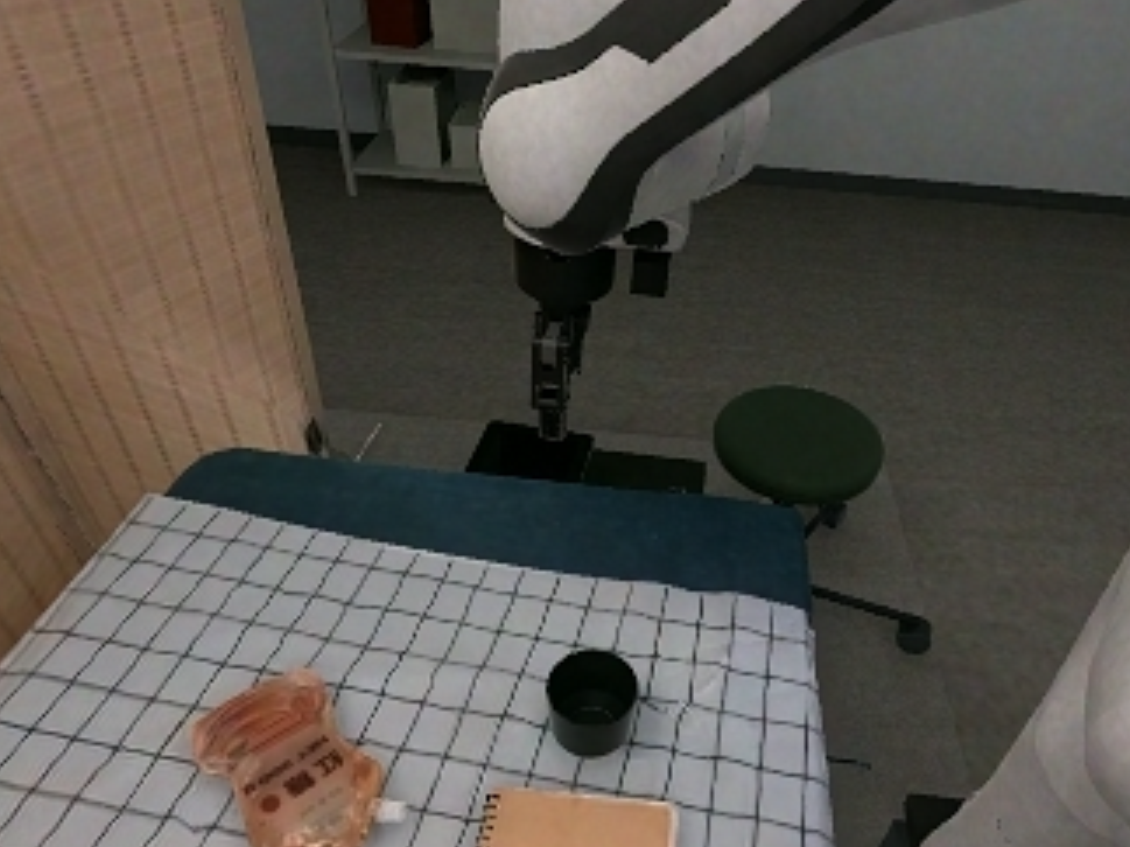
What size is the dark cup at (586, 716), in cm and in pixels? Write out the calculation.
True size ~ 8.6 cm
Edges: (579, 755), (599, 651)
Size in pixels = sqrt((599 - 579)**2 + (755 - 651)**2) = 106 px
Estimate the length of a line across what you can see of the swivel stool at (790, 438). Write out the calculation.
True size ~ 30.6 cm
Edges: (737, 395), (860, 495)
Size in pixels = sqrt((860 - 737)**2 + (495 - 395)**2) = 159 px
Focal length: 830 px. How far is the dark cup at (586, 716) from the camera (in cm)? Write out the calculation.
Distance from the camera = focal length * true size / size in pixels = 830 * 8.6 / 106 = 67.3 cm
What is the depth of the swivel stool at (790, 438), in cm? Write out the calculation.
Distance from the camera = focal length * true size / size in pixels = 830 * 30.6 / 159 = 159.7 cm
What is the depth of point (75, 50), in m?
0.98
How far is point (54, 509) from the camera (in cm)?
111.6
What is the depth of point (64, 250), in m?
1.04
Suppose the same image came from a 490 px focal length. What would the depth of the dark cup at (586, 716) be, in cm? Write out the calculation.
Distance from the camera = focal length * true size / size in pixels = 490 * 8.6 / 106 = 39.8 cm
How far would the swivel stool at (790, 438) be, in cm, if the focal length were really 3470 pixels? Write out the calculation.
Distance from the camera = focal length * true size / size in pixels = 3470 * 30.6 / 159 = 667.8 cm
